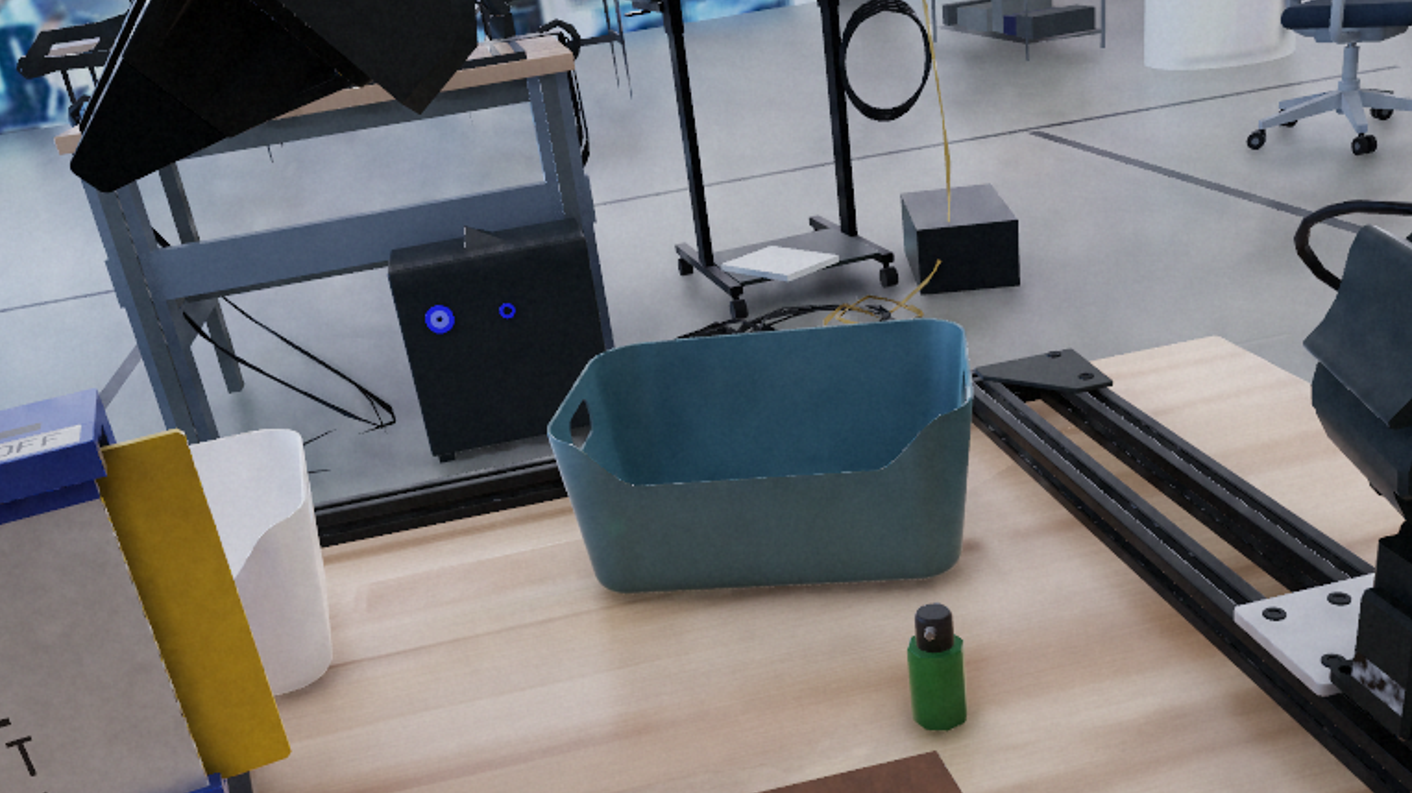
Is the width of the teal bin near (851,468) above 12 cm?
yep
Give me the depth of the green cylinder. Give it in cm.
The green cylinder sits about 47.0 cm away.
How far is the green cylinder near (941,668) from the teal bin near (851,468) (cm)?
Somewhere around 23.5 cm.
